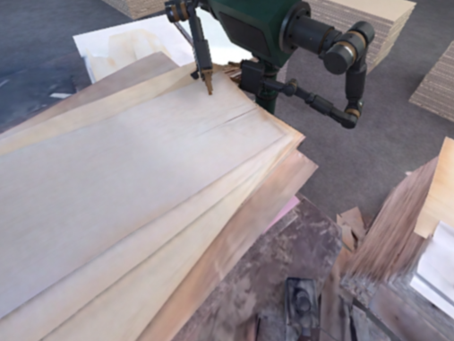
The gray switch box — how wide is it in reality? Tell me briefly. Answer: The estimated width of the gray switch box is 7.6 cm.
